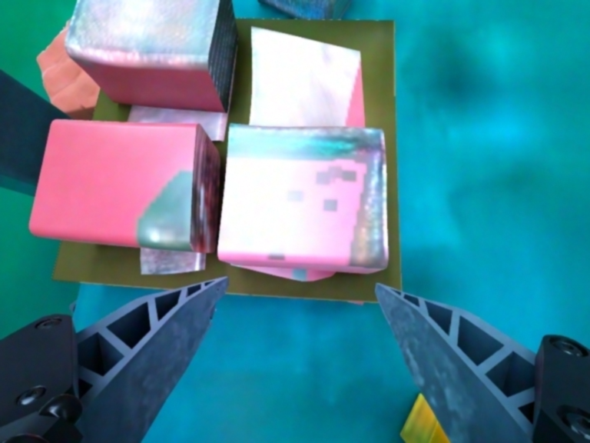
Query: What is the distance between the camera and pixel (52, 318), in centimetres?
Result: 5.9 cm
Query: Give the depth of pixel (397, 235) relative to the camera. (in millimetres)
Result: 253 mm
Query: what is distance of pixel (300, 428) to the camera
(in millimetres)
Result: 283 mm
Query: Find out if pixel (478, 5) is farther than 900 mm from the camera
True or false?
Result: False
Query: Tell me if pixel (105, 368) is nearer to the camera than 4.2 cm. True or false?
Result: False
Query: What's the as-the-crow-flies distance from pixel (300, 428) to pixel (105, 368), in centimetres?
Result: 29.5 cm
